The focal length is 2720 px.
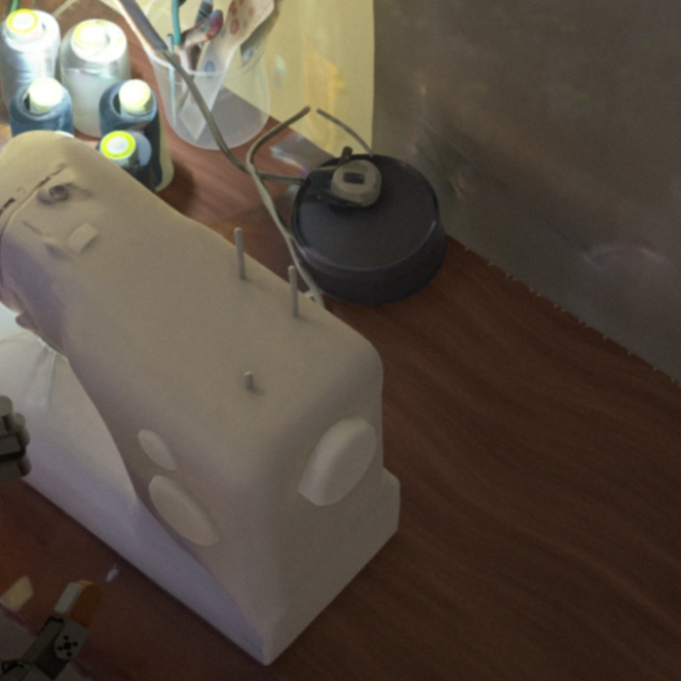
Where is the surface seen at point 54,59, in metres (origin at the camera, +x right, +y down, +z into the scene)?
(-0.243, -0.239, 2.308)

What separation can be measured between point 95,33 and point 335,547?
0.520m

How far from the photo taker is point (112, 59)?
2.278 meters

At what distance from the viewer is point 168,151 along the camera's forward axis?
2320 millimetres

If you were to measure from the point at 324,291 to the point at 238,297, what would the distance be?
1.139ft

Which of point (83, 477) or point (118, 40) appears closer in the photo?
point (83, 477)

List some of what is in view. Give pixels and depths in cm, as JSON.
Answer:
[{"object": "round dark container", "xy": [396, 289], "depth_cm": 224.6}, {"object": "white sewing machine", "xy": [202, 387], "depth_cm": 188.2}]

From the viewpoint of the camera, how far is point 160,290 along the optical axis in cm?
192.6

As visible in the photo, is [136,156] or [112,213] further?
[136,156]

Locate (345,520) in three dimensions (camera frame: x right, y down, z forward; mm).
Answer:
(4, 134, 2020)

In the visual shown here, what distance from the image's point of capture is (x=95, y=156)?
6.559 feet

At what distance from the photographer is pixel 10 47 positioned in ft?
7.500

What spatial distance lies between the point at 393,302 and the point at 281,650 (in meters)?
0.339

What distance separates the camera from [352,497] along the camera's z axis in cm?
200.5

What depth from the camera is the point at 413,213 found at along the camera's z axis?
224.6cm

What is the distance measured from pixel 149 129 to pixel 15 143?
9.69 inches

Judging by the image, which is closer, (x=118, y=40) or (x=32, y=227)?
(x=32, y=227)

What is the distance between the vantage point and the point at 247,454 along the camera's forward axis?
185.8cm
